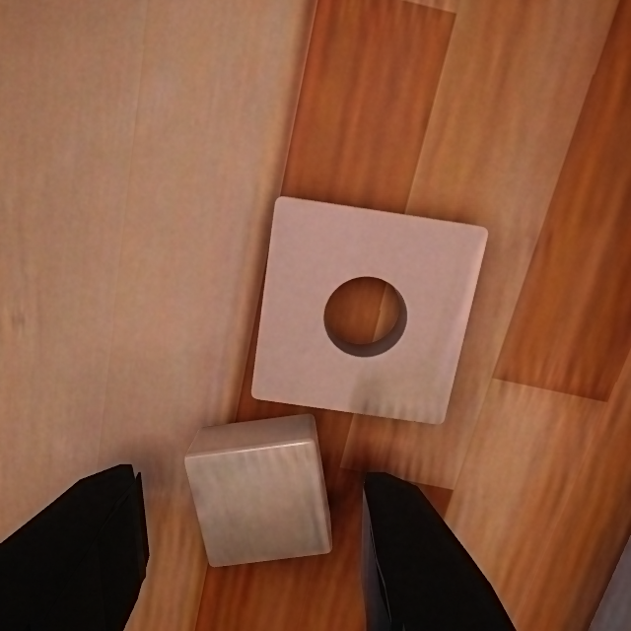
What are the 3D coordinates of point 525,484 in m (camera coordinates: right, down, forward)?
(0.054, 0.044, 0.119)

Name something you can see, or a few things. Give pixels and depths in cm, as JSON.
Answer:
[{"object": "plain wooden block", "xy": [277, 473], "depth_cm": 10.1}]

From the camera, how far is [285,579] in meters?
0.126

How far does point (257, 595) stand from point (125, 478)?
2.40 inches

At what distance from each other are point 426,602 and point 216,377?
67mm

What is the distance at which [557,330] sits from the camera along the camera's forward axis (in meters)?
0.109

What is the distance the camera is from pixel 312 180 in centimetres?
10.0

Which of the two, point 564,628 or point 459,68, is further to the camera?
point 564,628

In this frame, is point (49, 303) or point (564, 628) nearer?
point (49, 303)

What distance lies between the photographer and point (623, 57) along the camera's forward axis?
9.4 centimetres

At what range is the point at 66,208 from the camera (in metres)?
0.102

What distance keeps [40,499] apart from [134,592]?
4.6cm

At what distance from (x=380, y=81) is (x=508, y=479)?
10.0 cm

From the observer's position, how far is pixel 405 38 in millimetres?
93

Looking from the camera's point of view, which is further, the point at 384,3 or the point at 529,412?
the point at 529,412

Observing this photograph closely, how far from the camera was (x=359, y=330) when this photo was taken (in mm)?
109

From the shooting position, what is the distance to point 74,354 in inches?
4.35

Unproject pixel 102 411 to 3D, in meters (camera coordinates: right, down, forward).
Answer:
(-0.053, 0.024, 0.114)
